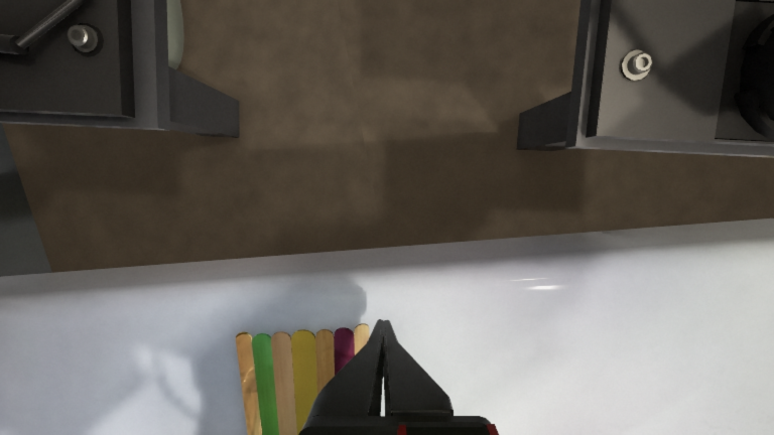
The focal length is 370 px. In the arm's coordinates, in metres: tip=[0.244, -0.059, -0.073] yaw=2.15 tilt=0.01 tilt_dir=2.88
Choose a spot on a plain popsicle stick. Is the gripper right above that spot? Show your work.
Plain popsicle stick: pixel (278, 357)
Going straight down, the gripper lands at: (384, 324)
Error right in the image ≈ -0.064 m
Error up in the image ≈ -0.021 m
Image right, in the arm's axes = (cos(yaw), sin(yaw)) = (cos(2.15), sin(2.15)) = (-0.547, 0.837)
Image up, in the arm's axes = (-sin(yaw), cos(yaw)) = (-0.837, -0.547)
Move = error right × image right + error up × image up = -0.064 × (-0.547, 0.837) + (-0.021) × (-0.837, -0.547) = (0.053, -0.042) m
Target = tip + move = (0.244, -0.059) + (0.053, -0.042) = (0.297, -0.101) m
Distance to move = √(0.053² + (-0.042)²) = 0.068 m
Lined up (within 0.02 m)? 0.068 ≥ 0.02, so no
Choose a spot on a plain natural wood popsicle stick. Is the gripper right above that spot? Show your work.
Plain natural wood popsicle stick: pixel (326, 348)
Going straight down, the gripper lands at: (384, 324)
Error right in the image ≈ -0.035 m
Error up in the image ≈ -0.015 m
Image right, in the arm's axes = (cos(yaw), sin(yaw)) = (cos(2.15), sin(2.15)) = (-0.547, 0.837)
Image up, in the arm's axes = (-sin(yaw), cos(yaw)) = (-0.837, -0.547)
Move = error right × image right + error up × image up = -0.035 × (-0.547, 0.837) + (-0.015) × (-0.837, -0.547) = (0.032, -0.021) m
Target = tip + move = (0.244, -0.059) + (0.032, -0.021) = (0.276, -0.080) m
Distance to move = √(0.032² + (-0.021)²) = 0.038 m
Lined up (within 0.02 m)? 0.038 ≥ 0.02, so no
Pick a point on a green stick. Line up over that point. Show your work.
Green stick: pixel (266, 414)
Going straight down, the gripper lands at: (384, 324)
Error right in the image ≈ -0.073 m
Error up in the image ≈ -0.057 m
Image right, in the arm's axes = (cos(yaw), sin(yaw)) = (cos(2.15), sin(2.15)) = (-0.547, 0.837)
Image up, in the arm's axes = (-sin(yaw), cos(yaw)) = (-0.837, -0.547)
Move = error right × image right + error up × image up = -0.073 × (-0.547, 0.837) + (-0.057) × (-0.837, -0.547) = (0.088, -0.030) m
Target = tip + move = (0.244, -0.059) + (0.088, -0.030) = (0.332, -0.089) m
Distance to move = √(0.088² + (-0.030)²) = 0.093 m
Lined up to begin with (within 0.02 m)? 0.093 ≥ 0.02, so no
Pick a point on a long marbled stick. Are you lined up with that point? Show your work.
Long marbled stick: pixel (253, 412)
Going straight down, the gripper lands at: (384, 324)
Error right in the image ≈ -0.081 m
Error up in the image ≈ -0.056 m
Image right, in the arm's axes = (cos(yaw), sin(yaw)) = (cos(2.15), sin(2.15)) = (-0.547, 0.837)
Image up, in the arm's axes = (-sin(yaw), cos(yaw)) = (-0.837, -0.547)
Move = error right × image right + error up × image up = -0.081 × (-0.547, 0.837) + (-0.056) × (-0.837, -0.547) = (0.091, -0.037) m
Target = tip + move = (0.244, -0.059) + (0.091, -0.037) = (0.335, -0.096) m
Distance to move = √(0.091² + (-0.037)²) = 0.098 m
Lined up (within 0.02 m)? 0.098 ≥ 0.02, so no
